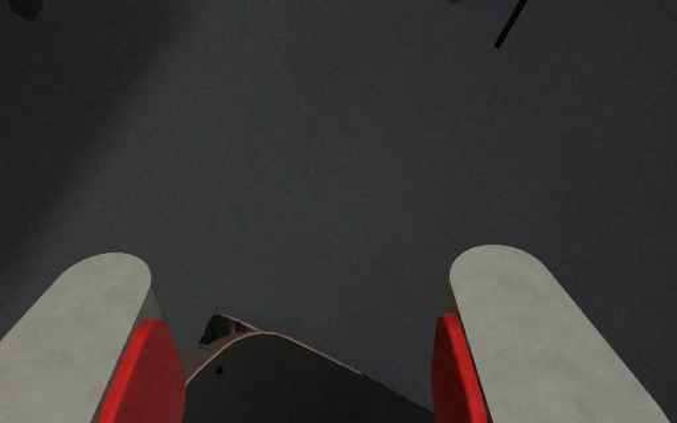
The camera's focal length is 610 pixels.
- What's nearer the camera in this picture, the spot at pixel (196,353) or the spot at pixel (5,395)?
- The spot at pixel (5,395).
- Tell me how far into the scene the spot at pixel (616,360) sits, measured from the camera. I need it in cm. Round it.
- Around 10 cm.
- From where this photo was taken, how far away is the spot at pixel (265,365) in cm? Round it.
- Around 92 cm.
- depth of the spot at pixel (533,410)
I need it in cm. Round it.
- Around 9 cm.
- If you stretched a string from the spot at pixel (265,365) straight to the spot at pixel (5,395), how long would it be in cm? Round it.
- Around 85 cm.
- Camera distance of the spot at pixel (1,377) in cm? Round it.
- Around 10 cm.
